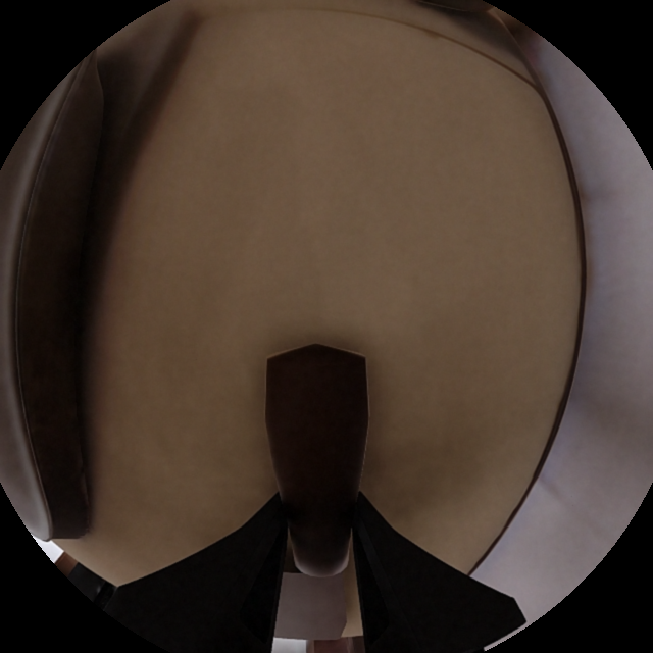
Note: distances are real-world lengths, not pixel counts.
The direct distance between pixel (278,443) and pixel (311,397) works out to 18 millimeters.
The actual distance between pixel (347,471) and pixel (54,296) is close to 136 millimeters.
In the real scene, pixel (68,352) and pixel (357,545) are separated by 153 millimeters, point to point.
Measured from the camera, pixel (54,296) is 61 millimeters away.
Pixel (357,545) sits 64 millimeters from the camera.
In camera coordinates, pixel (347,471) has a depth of 61 millimeters.
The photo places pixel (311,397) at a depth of 56 millimeters.
